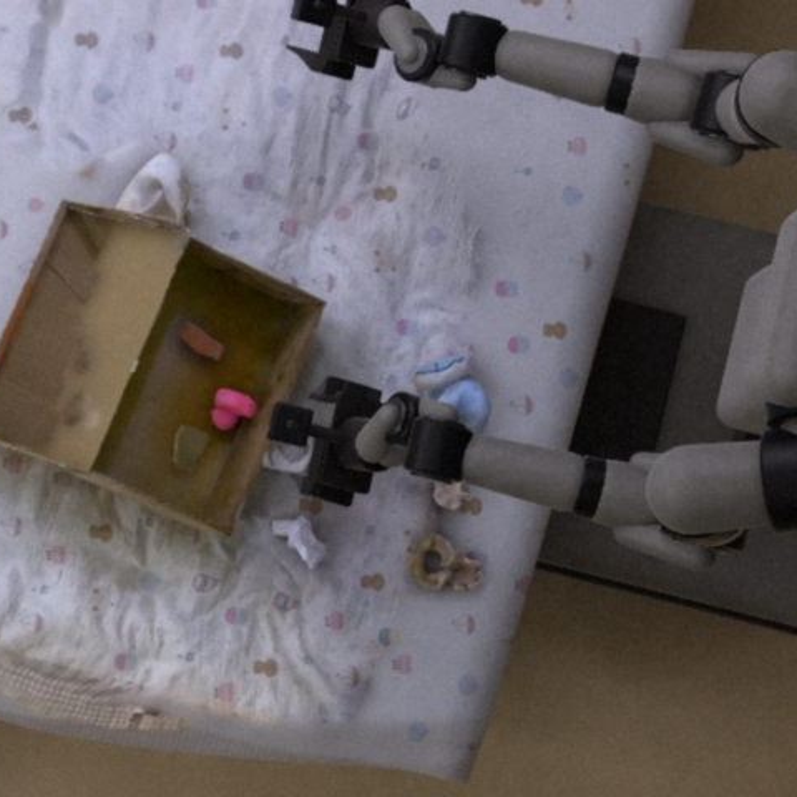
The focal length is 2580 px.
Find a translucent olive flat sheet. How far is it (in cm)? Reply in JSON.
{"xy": [188, 439], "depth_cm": 291.6}
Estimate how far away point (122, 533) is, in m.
2.914
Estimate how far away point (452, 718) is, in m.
2.896
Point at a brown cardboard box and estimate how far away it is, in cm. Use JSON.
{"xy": [102, 374], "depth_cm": 281.4}
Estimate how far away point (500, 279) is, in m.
2.953
